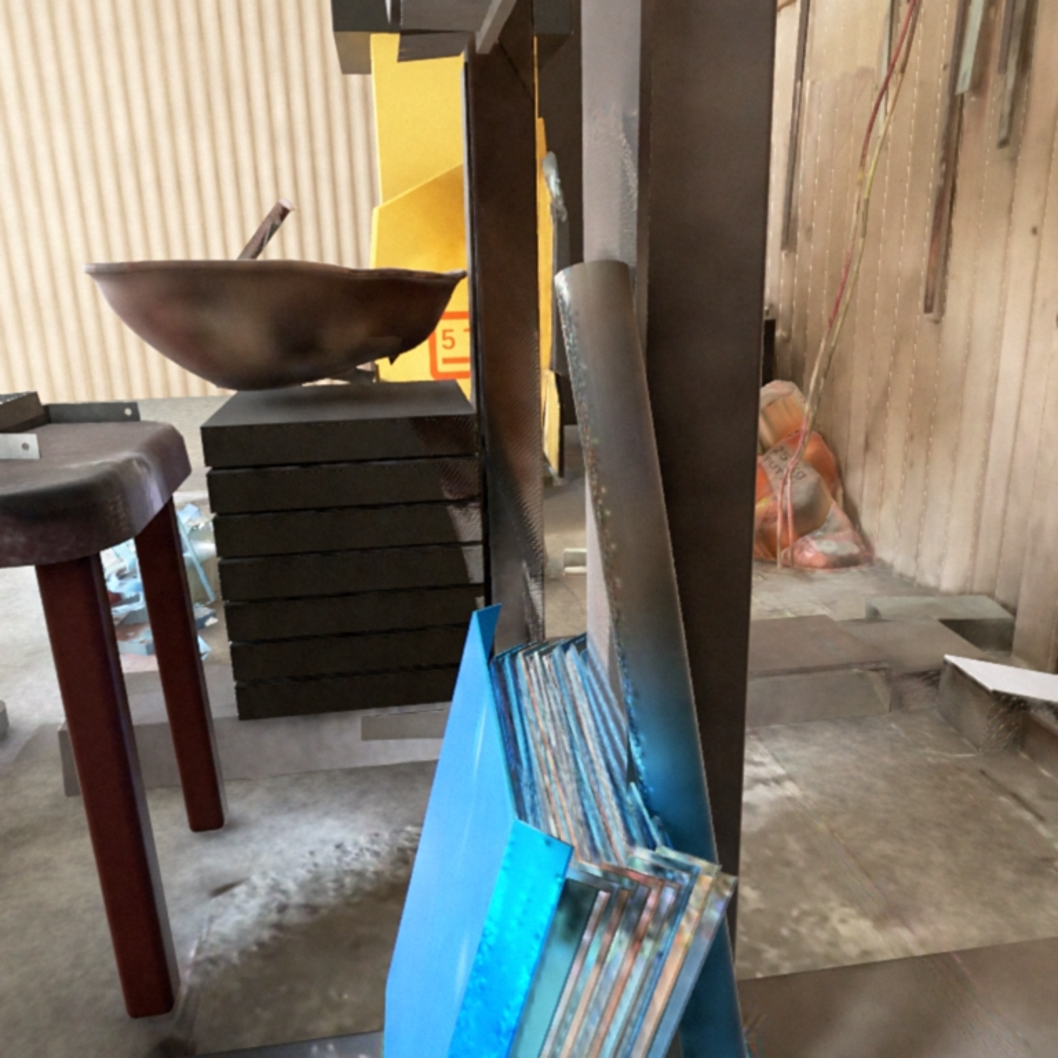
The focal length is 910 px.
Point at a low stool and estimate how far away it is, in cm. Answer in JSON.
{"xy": [91, 493], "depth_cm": 56.9}
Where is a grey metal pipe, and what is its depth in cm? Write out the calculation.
Pixel: (609, 402)
Edges: (602, 569), (672, 559)
Span in the image = sqrt((672 - 602)^2 + (569 - 559)^2) = 71 px
True span: about 2.9 cm
Distance = focal length * true span / span in the image = 910 * 2.9 / 71 = 37.2 cm
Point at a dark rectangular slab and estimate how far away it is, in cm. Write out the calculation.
Pixel: (269, 612)
Edges: (226, 622), (484, 603)
Span in the image = sqrt((484 - 226)^2 + (622 - 603)^2) = 259 px
True span: about 26.6 cm
Distance = focal length * true span / span in the image = 910 * 26.6 / 259 = 93.5 cm
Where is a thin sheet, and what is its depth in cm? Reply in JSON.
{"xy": [555, 788], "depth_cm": 41.3}
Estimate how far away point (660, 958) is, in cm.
36.1
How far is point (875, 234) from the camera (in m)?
1.554
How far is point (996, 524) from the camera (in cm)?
129.8
